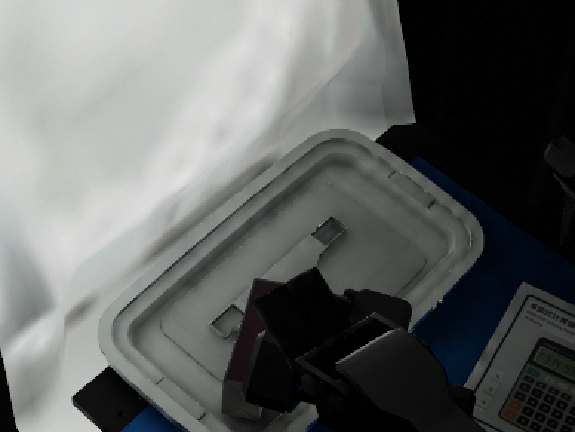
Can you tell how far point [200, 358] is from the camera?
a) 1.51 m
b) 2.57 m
a) 1.51 m
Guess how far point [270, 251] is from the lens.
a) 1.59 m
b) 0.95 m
a) 1.59 m
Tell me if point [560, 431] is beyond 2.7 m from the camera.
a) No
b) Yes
a) No
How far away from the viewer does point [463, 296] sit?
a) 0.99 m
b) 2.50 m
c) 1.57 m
c) 1.57 m
